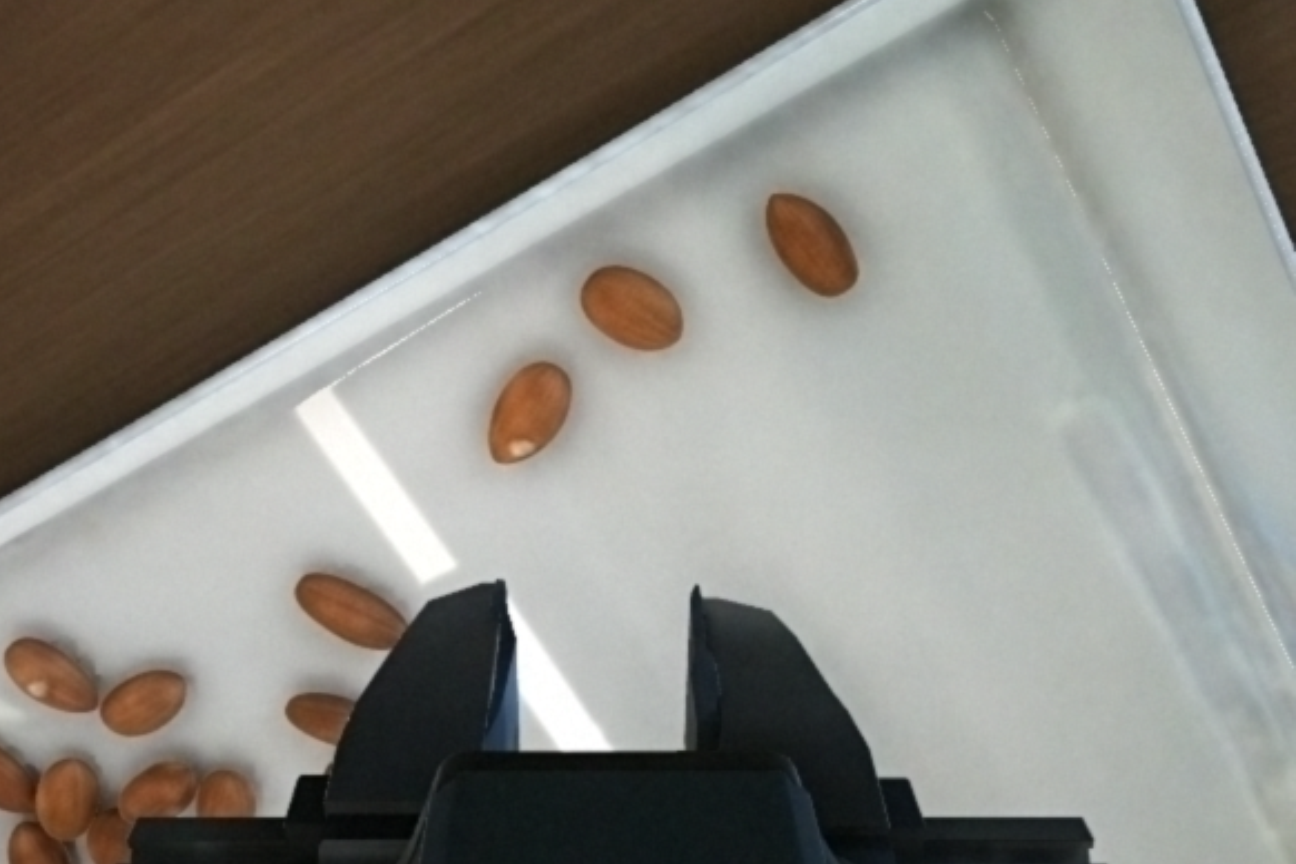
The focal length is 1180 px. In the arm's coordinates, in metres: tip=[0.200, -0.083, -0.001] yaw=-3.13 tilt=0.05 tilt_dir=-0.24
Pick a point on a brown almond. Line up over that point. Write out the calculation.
Brown almond: pixel (355, 622)
Where the gripper would land: (612, 460)
Error right in the picture ≈ -0.047 m
Error up in the picture ≈ -0.031 m
Picture right, in the arm's axes = (cos(yaw), sin(yaw)) = (cos(-3.13), sin(-3.13)) = (-1.000, -0.012)
Picture up, in the arm's axes = (-sin(yaw), cos(yaw)) = (0.012, -1.000)
Move = error right × picture right + error up × picture up = -0.047 × (-1.000, -0.012) + (-0.031) × (0.012, -1.000) = (0.047, 0.032) m
Goal = tip + move = (0.200, -0.083) + (0.047, 0.032) = (0.247, -0.051) m
Length of the move = √(0.047² + 0.032²) = 0.057 m
Lined up before the move (within 0.02 m)? 0.057 ≥ 0.02, so no
